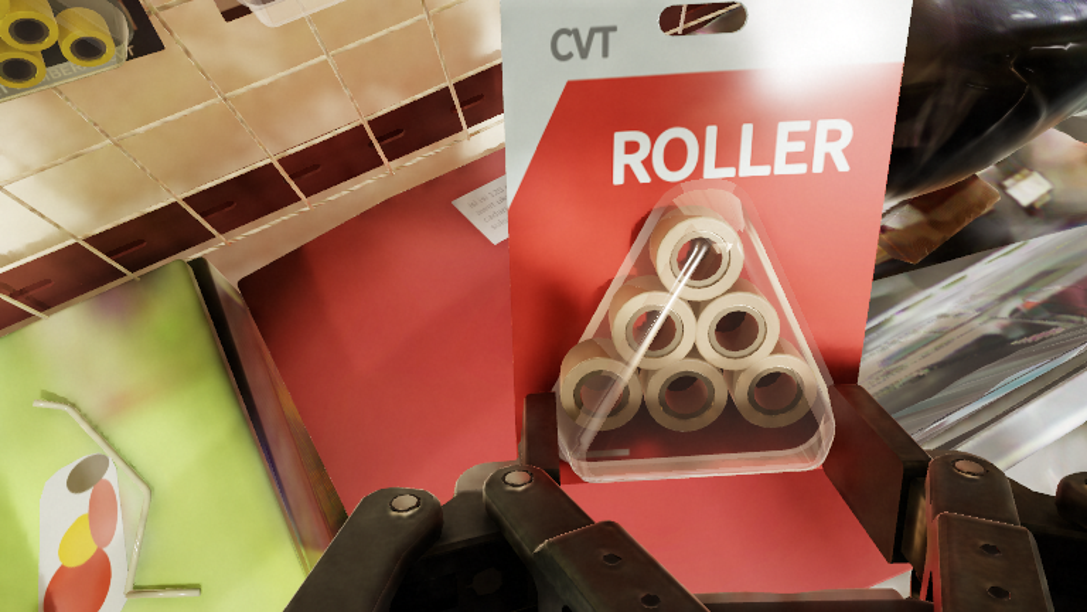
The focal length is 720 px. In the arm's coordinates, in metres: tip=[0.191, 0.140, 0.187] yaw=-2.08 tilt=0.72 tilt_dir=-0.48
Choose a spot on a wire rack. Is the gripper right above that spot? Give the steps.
Wire rack: pixel (154, 13)
Going straight down, the gripper lands at: (627, 530)
Error right in the image ≈ -0.175 m
Error up in the image ≈ 0.166 m
Image right, in the arm's axes = (cos(yaw), sin(yaw)) = (cos(-2.08), sin(-2.08)) = (-0.487, -0.873)
Image up, in the arm's axes = (-sin(yaw), cos(yaw)) = (0.873, -0.487)
Move = error right × image right + error up × image up = -0.175 × (-0.487, -0.873) + 0.166 × (0.873, -0.487) = (0.230, 0.072) m
Target = tip + move = (0.191, 0.140) + (0.230, 0.072) = (0.421, 0.212) m
Length of the move = √(0.230² + 0.072²) = 0.241 m
Lined up (within 0.02 m)? 0.241 ≥ 0.02, so no
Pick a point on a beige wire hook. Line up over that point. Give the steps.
Beige wire hook: pixel (143, 489)
Going straight down, the gripper lands at: (627, 530)
Error right in the image ≈ -0.225 m
Error up in the image ≈ 0.017 m
Image right, in the arm's axes = (cos(yaw), sin(yaw)) = (cos(-2.08), sin(-2.08)) = (-0.487, -0.873)
Image up, in the arm's axes = (-sin(yaw), cos(yaw)) = (0.873, -0.487)
Move = error right × image right + error up × image up = -0.225 × (-0.487, -0.873) + 0.017 × (0.873, -0.487) = (0.124, 0.188) m
Target = tip + move = (0.191, 0.140) + (0.124, 0.188) = (0.315, 0.328) m
Length of the move = √(0.124² + 0.188²) = 0.225 m
Lined up already (within 0.02 m)? 0.225 ≥ 0.02, so no
